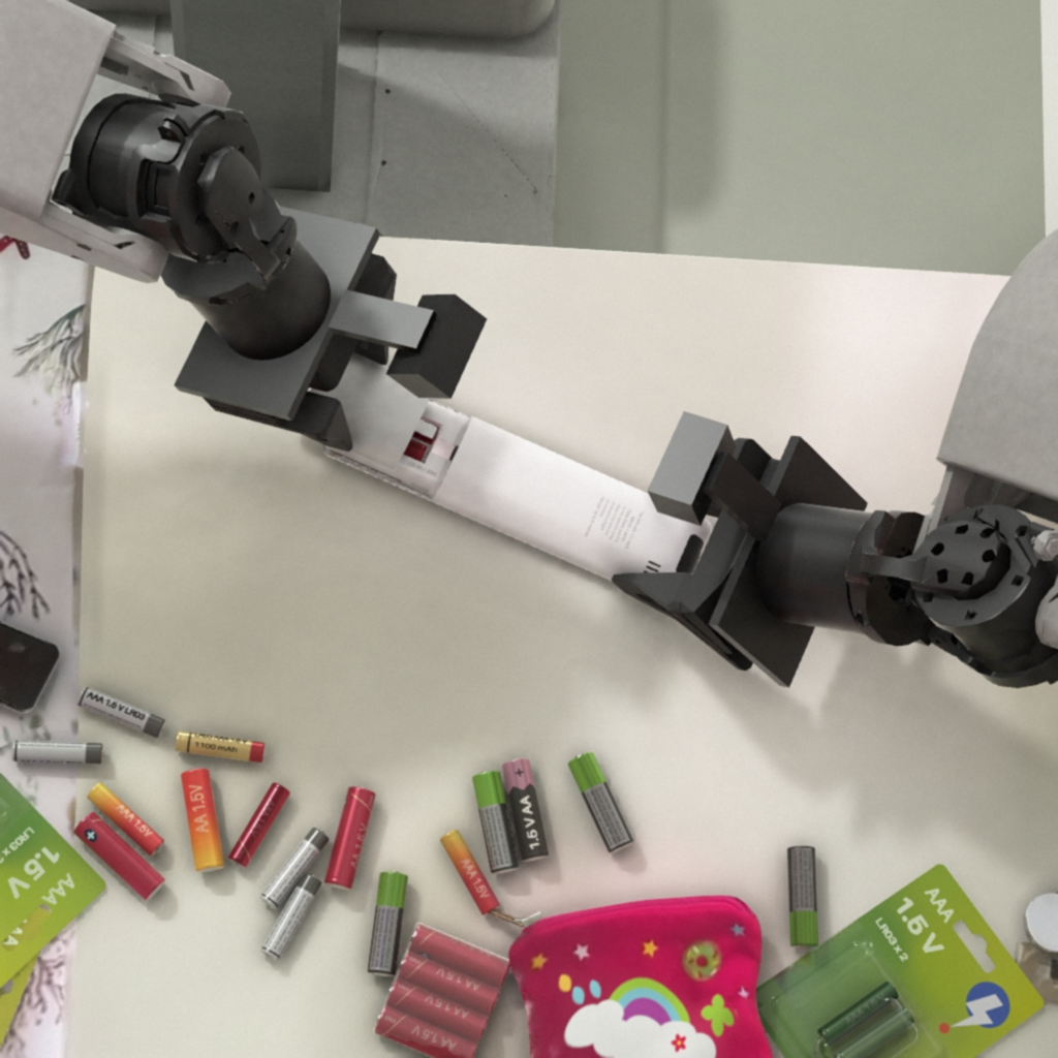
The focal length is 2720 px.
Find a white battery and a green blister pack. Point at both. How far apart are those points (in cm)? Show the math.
White battery: at (289, 871), depth ~ 130.8 cm
Green blister pack: at (888, 970), depth ~ 133.0 cm
Difference in the image plane ~ 29.5 cm
Depth difference = 133.0 - 130.8 = 2.2 cm
Distance = sqrt(difference in the image plane**2 + depth difference**2) = sqrt(29.5**2 + 2.2**2) = 29.6 cm
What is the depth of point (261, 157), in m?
2.212
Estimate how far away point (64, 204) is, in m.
1.170
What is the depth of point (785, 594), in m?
1.268
